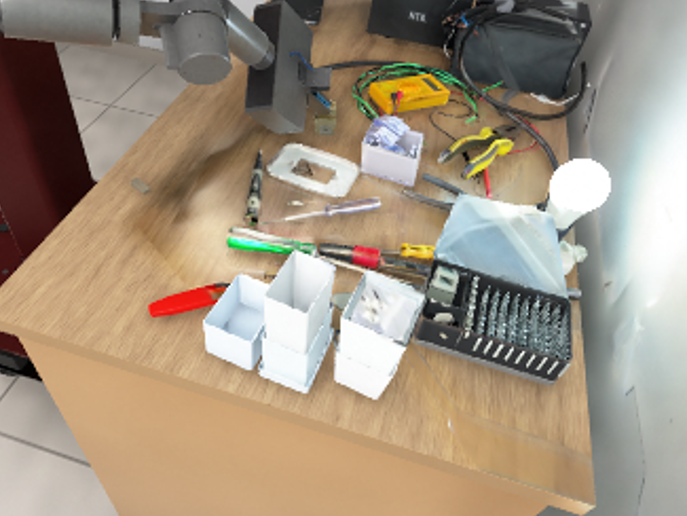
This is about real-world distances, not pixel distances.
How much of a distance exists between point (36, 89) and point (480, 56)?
78.8cm

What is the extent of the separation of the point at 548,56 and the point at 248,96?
0.610 meters

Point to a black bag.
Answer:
(537, 47)

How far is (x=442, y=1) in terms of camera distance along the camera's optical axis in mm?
1038

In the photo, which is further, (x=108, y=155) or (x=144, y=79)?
(x=144, y=79)

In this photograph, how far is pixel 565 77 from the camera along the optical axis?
100.0 centimetres

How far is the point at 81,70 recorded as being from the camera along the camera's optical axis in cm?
230.8

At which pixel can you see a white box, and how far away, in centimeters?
[362,339], 50.2 centimeters

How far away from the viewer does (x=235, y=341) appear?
0.519 metres

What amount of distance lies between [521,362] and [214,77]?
0.438 metres

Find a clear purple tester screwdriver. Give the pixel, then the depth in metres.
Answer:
(375, 206), 0.740 metres

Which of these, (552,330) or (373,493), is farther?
(373,493)

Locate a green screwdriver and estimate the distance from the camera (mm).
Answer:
[256, 242], 648 mm

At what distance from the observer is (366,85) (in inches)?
38.90

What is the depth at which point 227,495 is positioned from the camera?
80.0 cm

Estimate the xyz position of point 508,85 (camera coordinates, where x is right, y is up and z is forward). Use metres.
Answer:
(0.313, 0.329, 1.039)

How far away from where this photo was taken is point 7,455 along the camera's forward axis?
1.144 metres

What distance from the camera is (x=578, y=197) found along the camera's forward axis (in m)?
0.613

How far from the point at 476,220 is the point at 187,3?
40.0 centimetres

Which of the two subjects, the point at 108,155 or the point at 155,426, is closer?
the point at 155,426

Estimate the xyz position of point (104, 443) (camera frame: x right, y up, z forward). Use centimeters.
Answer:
(-36.7, -28.4, 78.1)
